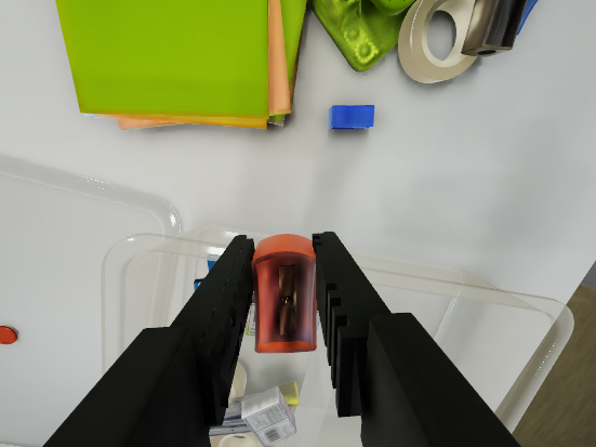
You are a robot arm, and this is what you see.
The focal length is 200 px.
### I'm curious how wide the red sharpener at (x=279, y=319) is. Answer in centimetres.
About 1.7 cm.

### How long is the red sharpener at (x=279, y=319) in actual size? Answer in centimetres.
About 3.6 cm.

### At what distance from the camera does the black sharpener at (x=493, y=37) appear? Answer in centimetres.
About 10.6 cm.

